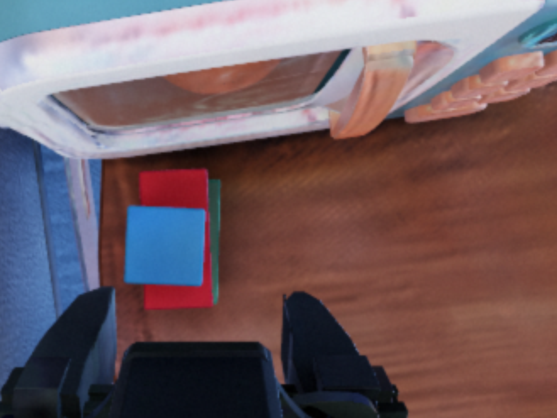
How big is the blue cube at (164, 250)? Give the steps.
Real span ≈ 2.9 cm
Endpoints: (163, 283), (166, 206)
Span in pixels = sqrt((166 - 163)^2 + (283 - 206)^2) = 77 px
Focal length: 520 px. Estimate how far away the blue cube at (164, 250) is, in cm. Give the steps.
Depth = focal length * real span / span in pixels = 520 * 2.9 / 77 = 19.6 cm
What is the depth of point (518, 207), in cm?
28.5
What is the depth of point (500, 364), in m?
0.283
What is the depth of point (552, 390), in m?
0.283
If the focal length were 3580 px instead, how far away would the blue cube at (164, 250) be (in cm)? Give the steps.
Depth = focal length * real span / span in pixels = 3580 * 2.9 / 77 = 134.8 cm
